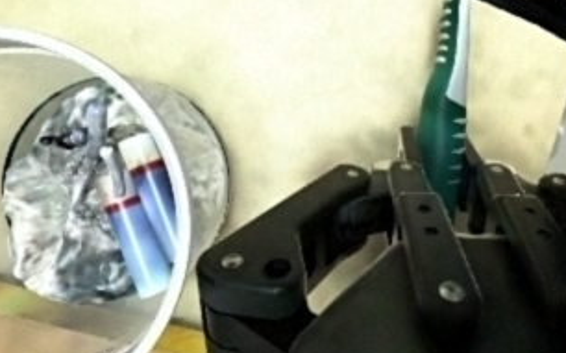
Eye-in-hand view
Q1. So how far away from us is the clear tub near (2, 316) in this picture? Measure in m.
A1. Its depth is about 0.18 meters.

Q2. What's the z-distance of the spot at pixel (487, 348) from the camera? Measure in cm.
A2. I'd say 6 centimeters.

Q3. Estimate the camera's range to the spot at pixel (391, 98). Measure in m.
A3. Estimated at 0.16 meters.

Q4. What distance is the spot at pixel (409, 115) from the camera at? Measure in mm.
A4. Approximately 160 millimeters.

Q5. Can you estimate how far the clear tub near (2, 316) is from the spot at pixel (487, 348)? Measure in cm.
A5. Estimated: 17 centimeters.

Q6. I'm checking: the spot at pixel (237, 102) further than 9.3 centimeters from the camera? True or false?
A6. true

